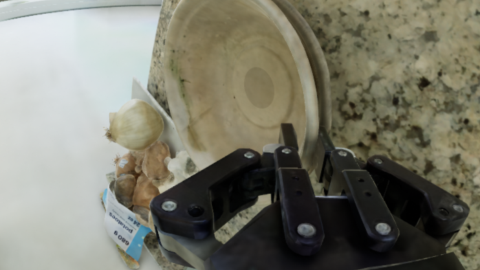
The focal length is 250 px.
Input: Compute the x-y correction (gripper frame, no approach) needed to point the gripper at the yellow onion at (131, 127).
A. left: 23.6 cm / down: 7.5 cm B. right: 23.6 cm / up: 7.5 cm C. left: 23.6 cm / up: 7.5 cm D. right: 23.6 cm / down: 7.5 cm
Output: A.
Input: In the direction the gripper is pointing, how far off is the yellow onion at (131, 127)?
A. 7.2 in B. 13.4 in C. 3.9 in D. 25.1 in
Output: A.
